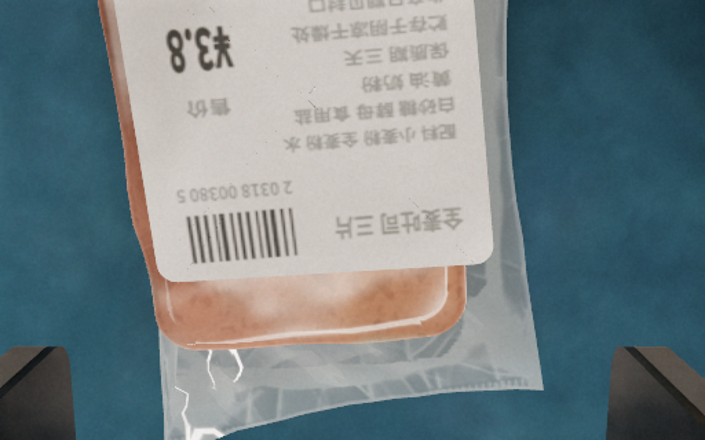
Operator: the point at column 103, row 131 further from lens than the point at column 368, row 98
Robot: Yes
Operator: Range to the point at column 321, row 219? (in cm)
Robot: 14.8 cm, roughly.
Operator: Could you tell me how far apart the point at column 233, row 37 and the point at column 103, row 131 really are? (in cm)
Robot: 6.3 cm
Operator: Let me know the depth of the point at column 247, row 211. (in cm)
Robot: Looks like 14.7 cm.
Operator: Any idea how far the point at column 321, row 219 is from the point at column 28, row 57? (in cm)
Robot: Looks like 9.3 cm.
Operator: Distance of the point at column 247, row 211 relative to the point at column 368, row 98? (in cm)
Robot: Straight line: 3.3 cm.
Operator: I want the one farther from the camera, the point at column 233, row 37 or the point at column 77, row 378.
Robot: Probably the point at column 77, row 378.
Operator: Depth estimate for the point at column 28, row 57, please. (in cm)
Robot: 18.4 cm from the camera.
